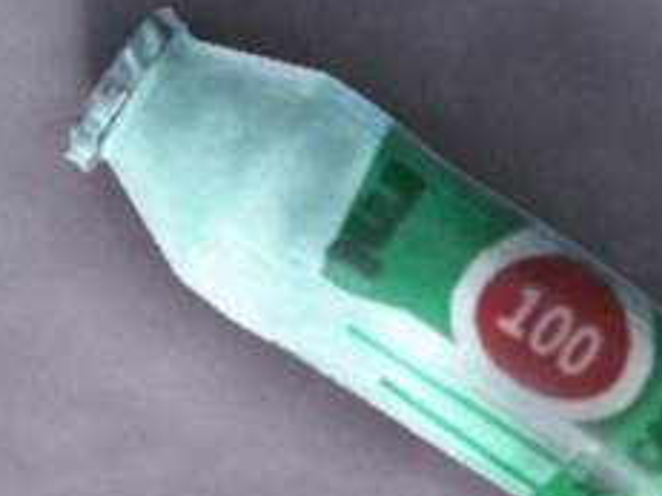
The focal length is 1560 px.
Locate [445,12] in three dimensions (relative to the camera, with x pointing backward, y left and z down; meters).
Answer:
(-0.244, -0.017, -0.036)

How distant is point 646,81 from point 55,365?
0.099 meters

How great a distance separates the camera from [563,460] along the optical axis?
207 mm

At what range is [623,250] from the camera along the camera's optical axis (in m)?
0.243

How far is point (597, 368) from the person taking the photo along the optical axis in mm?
204

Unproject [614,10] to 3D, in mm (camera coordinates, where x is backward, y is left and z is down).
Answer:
(-248, -43, -36)

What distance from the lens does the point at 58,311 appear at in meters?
0.230

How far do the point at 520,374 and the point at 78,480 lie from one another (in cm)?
6.8

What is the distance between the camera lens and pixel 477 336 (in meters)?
0.203

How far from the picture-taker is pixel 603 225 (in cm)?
24.4

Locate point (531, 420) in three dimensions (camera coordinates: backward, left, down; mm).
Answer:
(-206, -26, 22)

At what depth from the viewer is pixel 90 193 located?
23.3 cm

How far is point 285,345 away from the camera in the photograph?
0.712 feet

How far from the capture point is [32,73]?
23.4 centimetres
